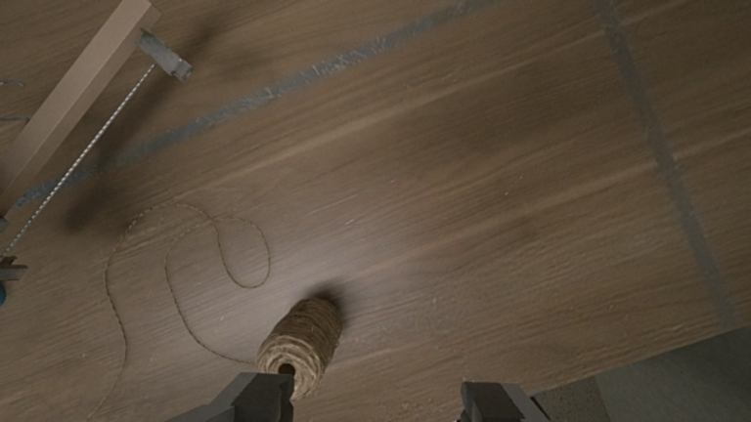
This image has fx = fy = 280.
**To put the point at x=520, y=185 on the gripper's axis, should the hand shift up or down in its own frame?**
Up.

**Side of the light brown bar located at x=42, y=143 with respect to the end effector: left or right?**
Left.

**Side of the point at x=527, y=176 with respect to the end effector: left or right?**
Right.

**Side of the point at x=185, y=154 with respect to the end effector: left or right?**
Left.

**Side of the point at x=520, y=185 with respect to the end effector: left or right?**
Right.

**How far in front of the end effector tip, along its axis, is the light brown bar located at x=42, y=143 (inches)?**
6.7 inches.

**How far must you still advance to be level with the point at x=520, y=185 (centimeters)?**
26.5 centimeters.

